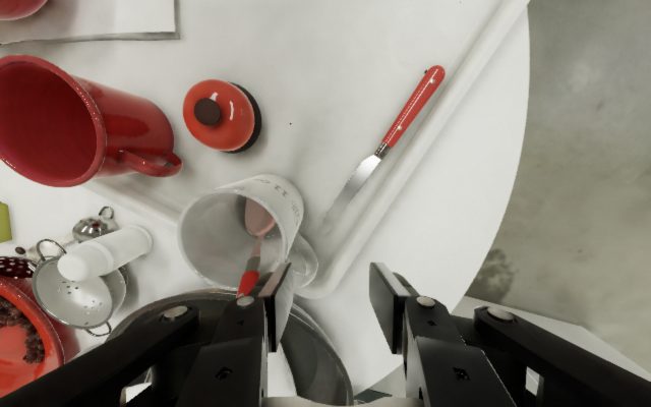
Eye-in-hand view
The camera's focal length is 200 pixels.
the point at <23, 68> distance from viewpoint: 14.4 cm
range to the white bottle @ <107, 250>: 20.9 cm
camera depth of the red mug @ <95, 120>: 14.3 cm
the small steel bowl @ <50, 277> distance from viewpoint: 24.5 cm
